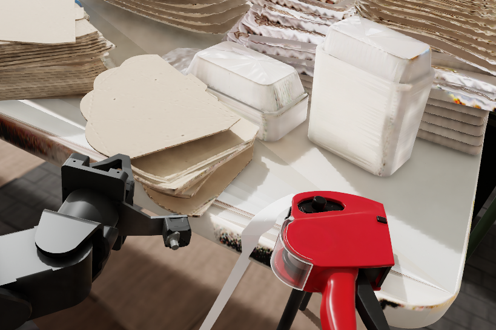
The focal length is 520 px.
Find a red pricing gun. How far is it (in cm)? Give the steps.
Location: (355, 248)
Endpoints: (273, 271), (386, 276)
Span in pixels = sqrt((386 - 273)^2 + (276 - 271)^2) = 113 px
Physical span: about 13.1 cm
Depth = focal length * physical span / span in pixels = 520 * 13.1 / 113 = 60.3 cm
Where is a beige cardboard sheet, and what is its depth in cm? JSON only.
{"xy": [154, 100], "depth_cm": 72.3}
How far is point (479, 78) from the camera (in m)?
0.825
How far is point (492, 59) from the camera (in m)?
0.784
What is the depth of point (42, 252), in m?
0.441
